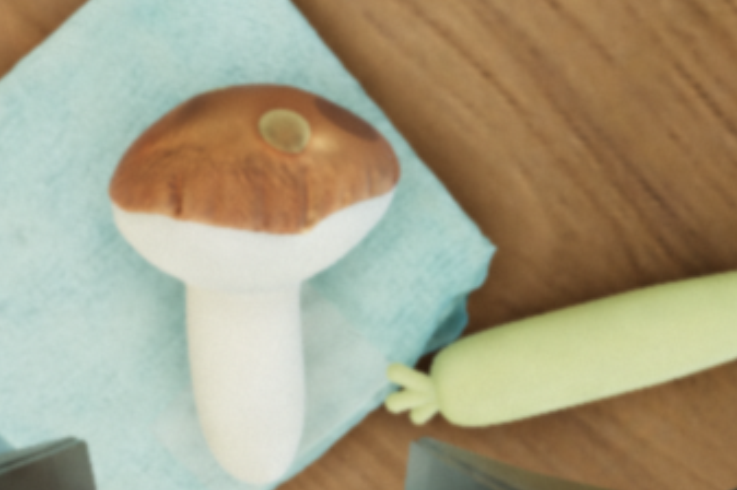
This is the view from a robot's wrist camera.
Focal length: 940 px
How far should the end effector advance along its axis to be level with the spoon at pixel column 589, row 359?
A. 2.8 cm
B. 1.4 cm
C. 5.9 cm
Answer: C
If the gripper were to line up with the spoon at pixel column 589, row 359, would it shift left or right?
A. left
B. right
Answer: B
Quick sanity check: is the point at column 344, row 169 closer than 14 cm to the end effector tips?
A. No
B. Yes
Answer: B
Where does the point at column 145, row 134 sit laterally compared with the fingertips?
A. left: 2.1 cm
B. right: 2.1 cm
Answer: A
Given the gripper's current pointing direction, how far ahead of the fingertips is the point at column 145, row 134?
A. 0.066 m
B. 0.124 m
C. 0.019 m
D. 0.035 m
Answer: A
